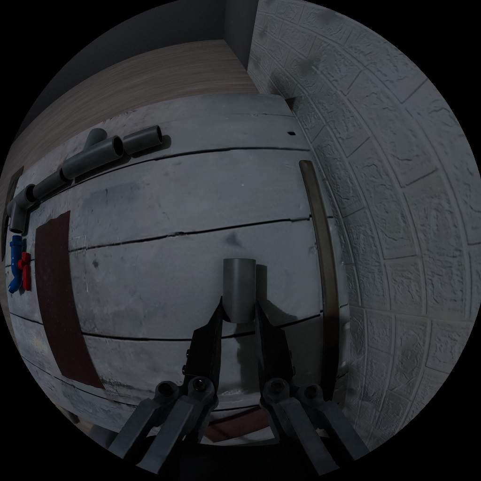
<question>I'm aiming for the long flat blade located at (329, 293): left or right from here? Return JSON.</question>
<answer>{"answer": "right"}</answer>
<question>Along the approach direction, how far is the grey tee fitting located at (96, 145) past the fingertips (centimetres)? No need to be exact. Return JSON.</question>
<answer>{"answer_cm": 5}</answer>
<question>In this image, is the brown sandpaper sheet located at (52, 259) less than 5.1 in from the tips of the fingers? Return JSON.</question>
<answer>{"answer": false}</answer>
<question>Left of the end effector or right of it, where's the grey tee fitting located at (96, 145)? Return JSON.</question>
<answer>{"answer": "left"}</answer>
